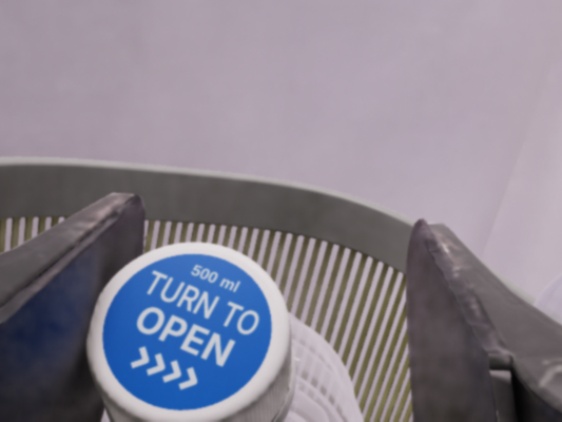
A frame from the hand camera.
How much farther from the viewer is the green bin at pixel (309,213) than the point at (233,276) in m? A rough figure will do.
approximately 0.28 m

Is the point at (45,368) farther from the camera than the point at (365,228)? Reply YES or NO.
NO

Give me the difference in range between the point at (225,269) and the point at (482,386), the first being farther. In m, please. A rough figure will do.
approximately 0.04 m

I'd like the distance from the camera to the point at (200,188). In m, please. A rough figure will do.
approximately 0.38 m

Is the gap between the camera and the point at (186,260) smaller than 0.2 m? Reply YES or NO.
YES

